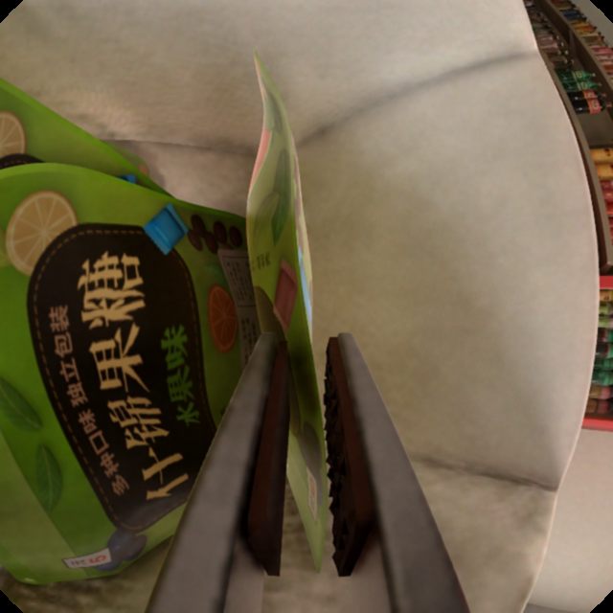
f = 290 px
<question>Estimate the distance from the camera to the green snack packet at (275, 257). A rough figure will do.</question>
<answer>7cm</answer>
<question>distance from the green snack packet at (275, 257) to the spot at pixel (559, 395)? A rough figure will do.</question>
<answer>11cm</answer>
<question>Who's closer to the camera, the spot at pixel (334, 58) or the spot at pixel (304, 153)?</question>
<answer>the spot at pixel (334, 58)</answer>
<question>Could you estimate how far the spot at pixel (514, 337) is from the camera? A rough figure will do.</question>
<answer>8cm</answer>
<question>I'd like the distance from the camera to the spot at pixel (229, 397). A rough figure will do.</question>
<answer>10cm</answer>
<question>Compare the depth of the spot at pixel (496, 357) and the spot at pixel (383, 296). Which is farther?</question>
<answer>the spot at pixel (383, 296)</answer>
